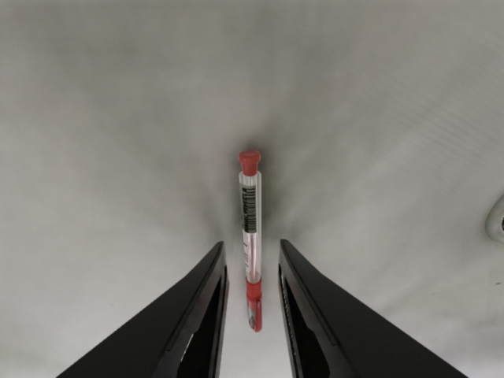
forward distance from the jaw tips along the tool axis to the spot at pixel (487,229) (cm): 0.6
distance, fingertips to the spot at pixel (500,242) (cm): 14.9
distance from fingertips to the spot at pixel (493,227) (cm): 13.6
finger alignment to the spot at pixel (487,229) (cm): 13.5 to the right, 0.7 up
